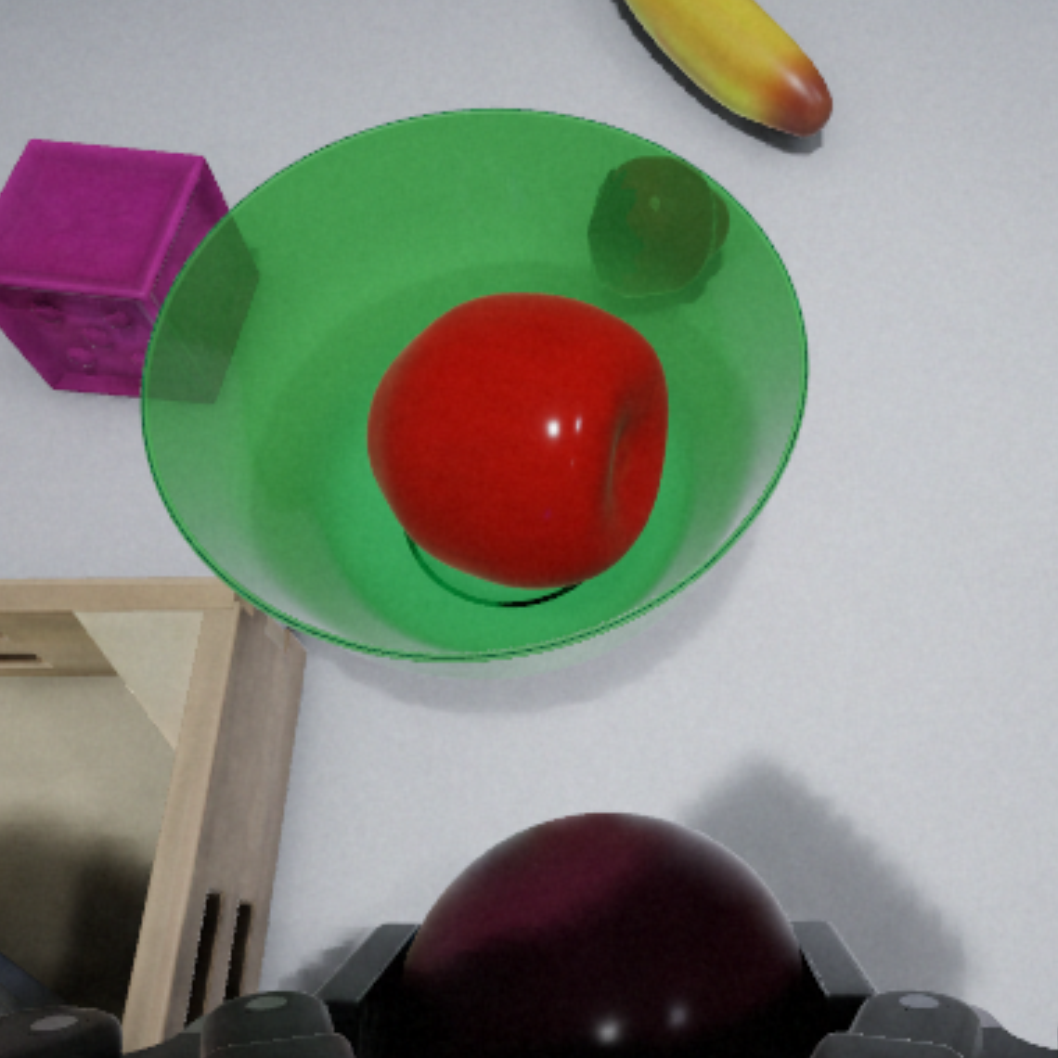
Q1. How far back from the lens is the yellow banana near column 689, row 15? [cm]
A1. 36.5 cm

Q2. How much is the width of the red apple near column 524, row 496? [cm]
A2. 7.9 cm

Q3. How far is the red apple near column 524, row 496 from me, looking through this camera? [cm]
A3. 23.8 cm

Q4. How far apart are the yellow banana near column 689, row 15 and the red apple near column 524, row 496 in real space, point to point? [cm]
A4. 22.1 cm

